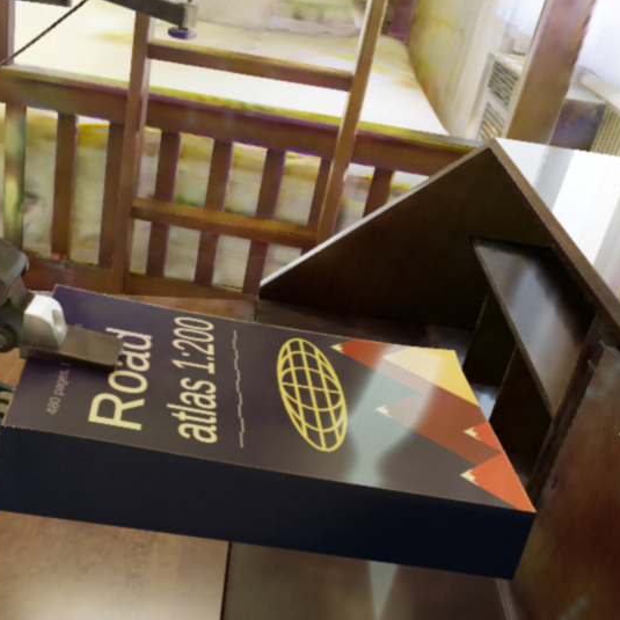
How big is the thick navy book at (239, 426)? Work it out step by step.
Real size ≈ 19.0 cm
Edges: (11, 395), (510, 463)
Size in pixels = √((510 - 11)² + (463 - 395)²) = 504 px
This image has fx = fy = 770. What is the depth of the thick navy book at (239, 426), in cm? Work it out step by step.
Distance = focal length × real size / size in pixels = 770 × 19.0 / 504 = 29.0 cm
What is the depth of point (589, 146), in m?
1.423
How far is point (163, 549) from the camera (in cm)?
63.0
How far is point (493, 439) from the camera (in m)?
0.312
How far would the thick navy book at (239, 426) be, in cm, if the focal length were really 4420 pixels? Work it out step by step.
Distance = focal length × real size / size in pixels = 4420 × 19.0 / 504 = 166.6 cm
